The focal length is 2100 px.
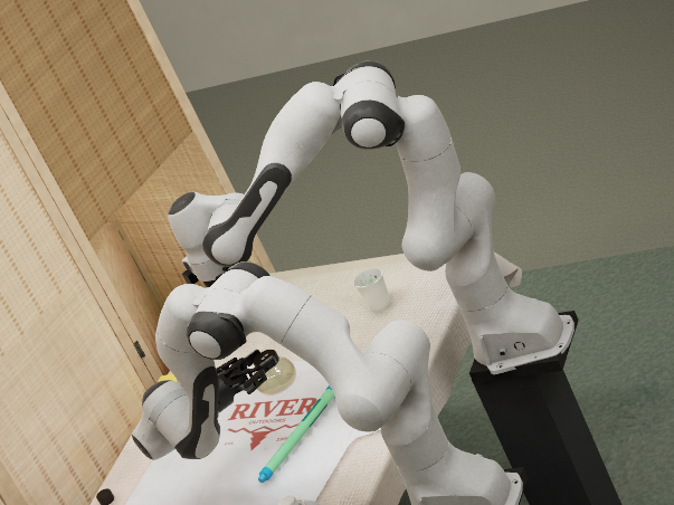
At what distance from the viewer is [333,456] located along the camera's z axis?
440.2cm

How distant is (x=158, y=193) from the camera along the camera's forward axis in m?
5.034

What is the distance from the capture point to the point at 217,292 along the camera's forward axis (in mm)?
3976

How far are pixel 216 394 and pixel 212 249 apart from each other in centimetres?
29.1

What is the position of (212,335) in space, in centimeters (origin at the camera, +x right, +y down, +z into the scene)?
(-23.2, 15.6, 391.9)

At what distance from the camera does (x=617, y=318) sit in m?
5.724

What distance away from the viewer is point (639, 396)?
5397mm

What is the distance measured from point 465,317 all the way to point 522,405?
23.2 centimetres

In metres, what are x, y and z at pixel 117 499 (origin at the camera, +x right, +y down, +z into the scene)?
(-0.481, 0.544, 4.607)

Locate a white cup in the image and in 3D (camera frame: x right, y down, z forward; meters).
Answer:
[364,280], at (0.064, 0.066, 4.833)

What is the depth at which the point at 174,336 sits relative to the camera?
405.8 centimetres

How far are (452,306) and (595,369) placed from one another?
0.978m

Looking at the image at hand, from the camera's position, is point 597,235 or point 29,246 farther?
point 597,235

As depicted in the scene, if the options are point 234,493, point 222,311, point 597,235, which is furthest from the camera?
point 597,235

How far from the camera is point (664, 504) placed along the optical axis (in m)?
5.006

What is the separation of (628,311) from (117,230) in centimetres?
155.5

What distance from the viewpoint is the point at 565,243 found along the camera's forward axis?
6154 millimetres

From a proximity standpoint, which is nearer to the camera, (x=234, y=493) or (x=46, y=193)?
(x=234, y=493)
